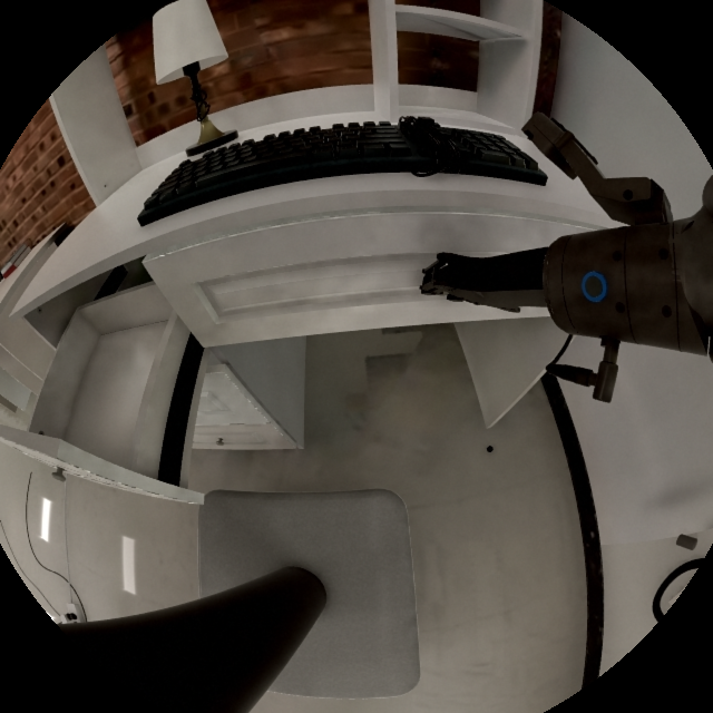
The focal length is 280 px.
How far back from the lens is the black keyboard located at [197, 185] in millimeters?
205
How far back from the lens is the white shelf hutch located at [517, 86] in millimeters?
310
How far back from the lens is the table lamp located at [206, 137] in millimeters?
406
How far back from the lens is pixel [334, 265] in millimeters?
253
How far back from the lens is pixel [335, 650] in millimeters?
324
